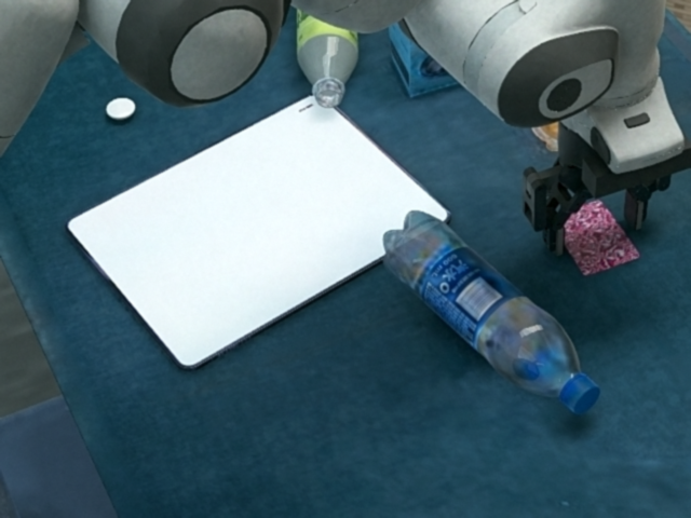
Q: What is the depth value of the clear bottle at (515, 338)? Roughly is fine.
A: Around 1.5 m
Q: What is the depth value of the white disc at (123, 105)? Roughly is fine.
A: Around 1.8 m
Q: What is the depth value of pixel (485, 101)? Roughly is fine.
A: Around 1.5 m
